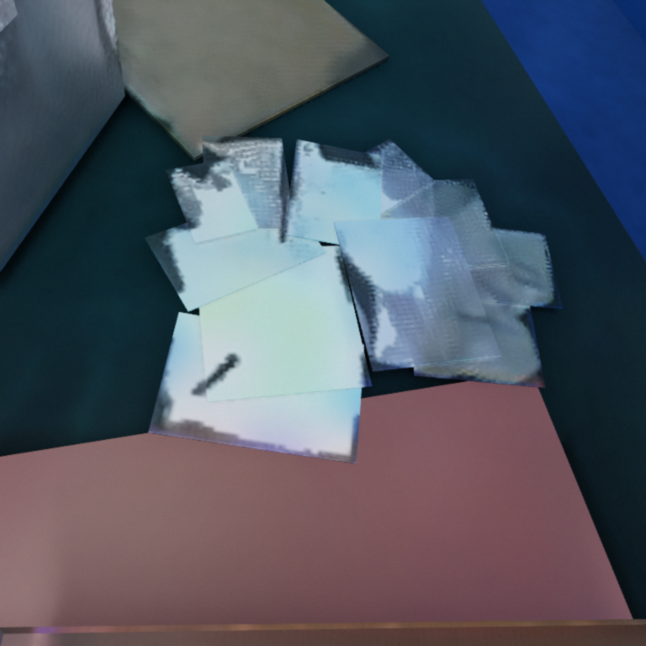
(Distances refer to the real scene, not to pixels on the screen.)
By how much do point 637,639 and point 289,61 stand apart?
0.202 metres

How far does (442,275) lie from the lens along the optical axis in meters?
0.175

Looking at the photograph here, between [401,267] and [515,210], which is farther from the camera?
[515,210]

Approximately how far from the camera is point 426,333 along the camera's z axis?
163mm

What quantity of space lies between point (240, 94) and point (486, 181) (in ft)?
0.304

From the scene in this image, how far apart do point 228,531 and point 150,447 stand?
0.027 metres

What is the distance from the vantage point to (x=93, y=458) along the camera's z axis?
134 mm

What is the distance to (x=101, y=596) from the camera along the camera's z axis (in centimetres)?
12.1

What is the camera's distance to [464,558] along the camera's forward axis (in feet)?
0.458

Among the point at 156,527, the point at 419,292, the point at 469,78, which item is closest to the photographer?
the point at 156,527

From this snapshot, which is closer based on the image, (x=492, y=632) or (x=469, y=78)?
(x=492, y=632)

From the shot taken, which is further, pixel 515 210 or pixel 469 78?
pixel 469 78

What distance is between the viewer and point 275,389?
5.89 inches

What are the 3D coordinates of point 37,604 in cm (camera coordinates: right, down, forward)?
(-5.9, 5.8, 11.8)

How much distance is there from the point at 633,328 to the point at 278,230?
119 mm

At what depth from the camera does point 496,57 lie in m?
0.246

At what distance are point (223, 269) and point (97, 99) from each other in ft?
0.205

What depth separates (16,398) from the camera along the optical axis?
140 mm

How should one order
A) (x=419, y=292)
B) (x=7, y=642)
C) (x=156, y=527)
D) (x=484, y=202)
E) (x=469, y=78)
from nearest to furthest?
(x=7, y=642) < (x=156, y=527) < (x=419, y=292) < (x=484, y=202) < (x=469, y=78)

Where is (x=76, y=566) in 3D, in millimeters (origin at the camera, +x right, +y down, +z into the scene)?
(-53, 52, 123)

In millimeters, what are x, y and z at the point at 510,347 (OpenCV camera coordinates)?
(56, 7, 171)

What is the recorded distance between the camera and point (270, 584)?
0.422 feet

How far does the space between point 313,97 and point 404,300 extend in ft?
0.297
